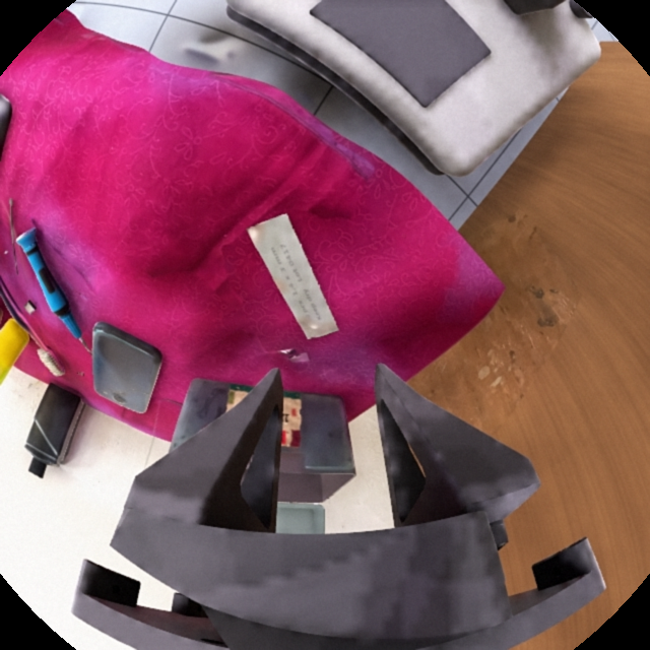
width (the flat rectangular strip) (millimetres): 23
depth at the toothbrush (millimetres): 183
